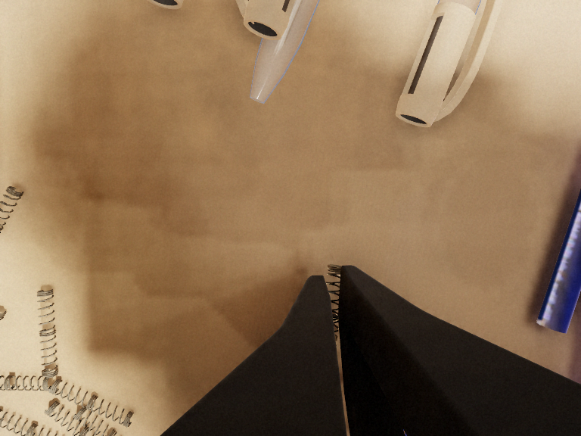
the spring seen at (45, 386) camera distance: 121 mm
lens-to-point (35, 268) distance: 123 mm
point (282, 132) distance from viewpoint: 118 mm
